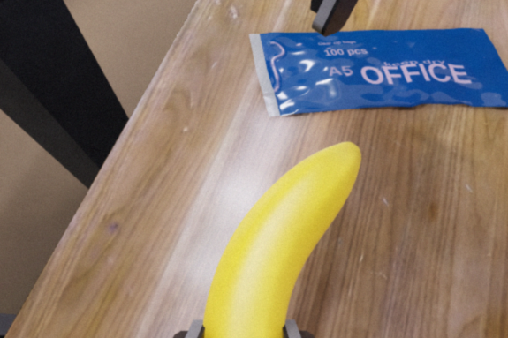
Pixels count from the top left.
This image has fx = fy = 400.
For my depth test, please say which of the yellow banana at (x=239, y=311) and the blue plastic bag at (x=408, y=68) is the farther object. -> the blue plastic bag
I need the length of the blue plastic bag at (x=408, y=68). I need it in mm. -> 290 mm
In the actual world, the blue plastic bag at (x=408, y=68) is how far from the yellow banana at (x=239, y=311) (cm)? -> 38.7 cm
